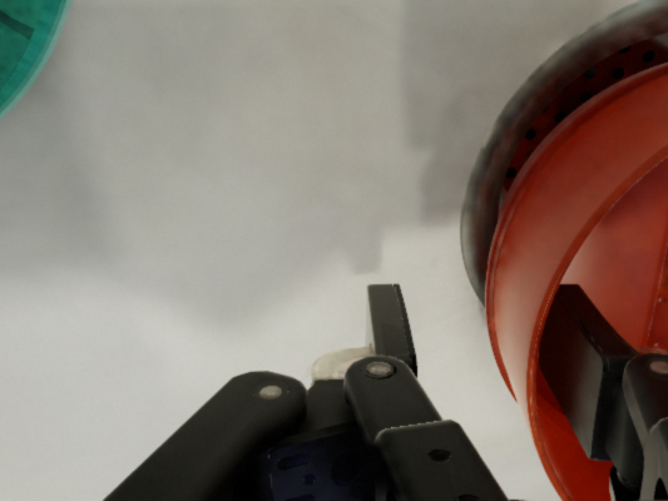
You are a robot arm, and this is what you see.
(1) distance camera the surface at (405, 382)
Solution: 12 centimeters
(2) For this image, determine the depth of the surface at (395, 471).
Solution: 9 centimeters
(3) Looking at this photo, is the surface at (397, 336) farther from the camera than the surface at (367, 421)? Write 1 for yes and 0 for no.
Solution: 1
